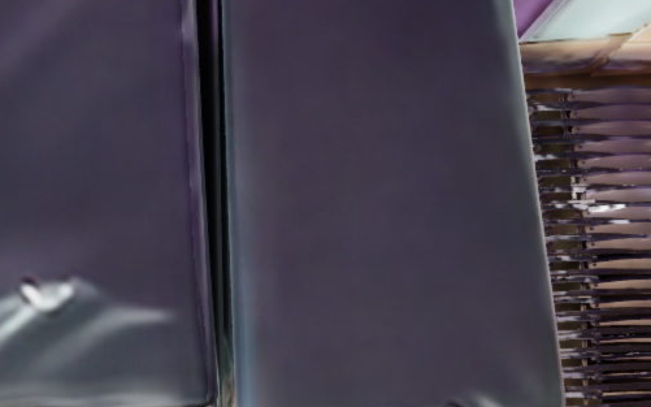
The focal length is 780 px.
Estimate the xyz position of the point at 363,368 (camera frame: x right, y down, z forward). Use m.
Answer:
(0.008, 0.036, 0.174)

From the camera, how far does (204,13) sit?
223mm

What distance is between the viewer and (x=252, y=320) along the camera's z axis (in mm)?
174

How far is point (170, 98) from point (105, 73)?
0.054ft

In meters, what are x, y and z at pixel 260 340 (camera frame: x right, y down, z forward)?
(-0.014, 0.030, 0.173)

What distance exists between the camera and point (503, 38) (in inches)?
7.56

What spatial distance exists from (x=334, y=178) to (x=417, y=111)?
0.085 feet

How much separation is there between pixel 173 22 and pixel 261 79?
25mm

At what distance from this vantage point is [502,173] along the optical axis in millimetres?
184

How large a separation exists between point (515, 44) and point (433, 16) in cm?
2.1

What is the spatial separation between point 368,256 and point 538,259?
0.127 ft

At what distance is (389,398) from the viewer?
17.4 cm

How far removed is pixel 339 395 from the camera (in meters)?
0.174

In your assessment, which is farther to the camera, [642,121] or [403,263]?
[642,121]

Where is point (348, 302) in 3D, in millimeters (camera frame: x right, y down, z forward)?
(5, 22, 176)

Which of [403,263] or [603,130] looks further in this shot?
[603,130]

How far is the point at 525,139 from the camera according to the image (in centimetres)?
18.8

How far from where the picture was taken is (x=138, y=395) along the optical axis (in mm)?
170

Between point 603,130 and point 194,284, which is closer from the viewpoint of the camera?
point 194,284

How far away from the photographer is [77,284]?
169 millimetres
